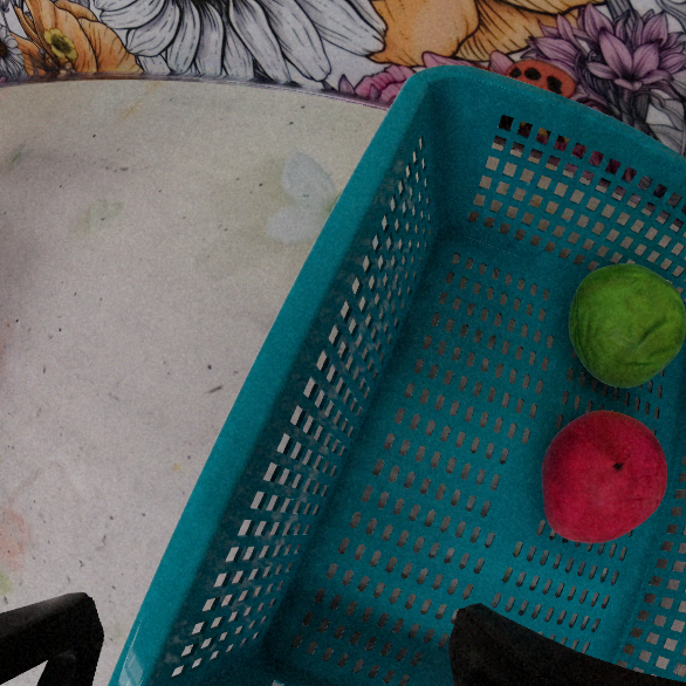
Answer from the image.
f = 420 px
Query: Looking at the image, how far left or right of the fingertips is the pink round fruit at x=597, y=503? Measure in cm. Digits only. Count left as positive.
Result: -13
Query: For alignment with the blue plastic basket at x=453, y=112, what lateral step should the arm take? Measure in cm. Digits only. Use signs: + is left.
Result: -8
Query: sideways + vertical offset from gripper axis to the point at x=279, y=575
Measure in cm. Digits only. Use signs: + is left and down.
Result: (1, 6)
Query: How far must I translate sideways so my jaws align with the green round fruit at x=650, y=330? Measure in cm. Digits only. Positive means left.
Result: -18
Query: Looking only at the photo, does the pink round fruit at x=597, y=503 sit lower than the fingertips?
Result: no
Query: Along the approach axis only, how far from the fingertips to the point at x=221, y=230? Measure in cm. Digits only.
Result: 22
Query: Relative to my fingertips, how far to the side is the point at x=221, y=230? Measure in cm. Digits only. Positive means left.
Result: 5
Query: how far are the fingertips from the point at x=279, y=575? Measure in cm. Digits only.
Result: 11
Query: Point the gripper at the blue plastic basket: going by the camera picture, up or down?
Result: up
